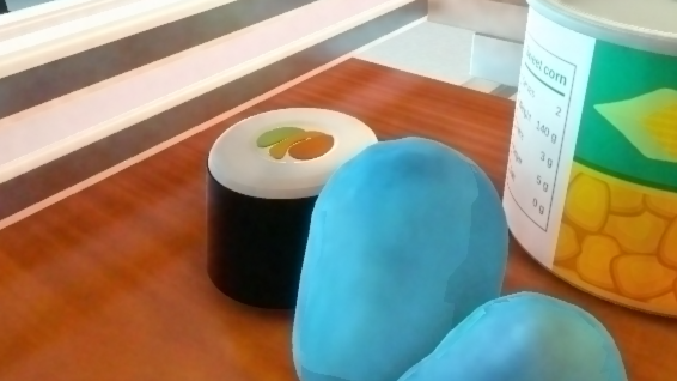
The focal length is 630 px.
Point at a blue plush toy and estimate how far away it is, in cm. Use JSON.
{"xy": [519, 373], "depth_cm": 5.1}
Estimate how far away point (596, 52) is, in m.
0.106
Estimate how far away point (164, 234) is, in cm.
14.8
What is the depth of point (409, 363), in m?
0.063
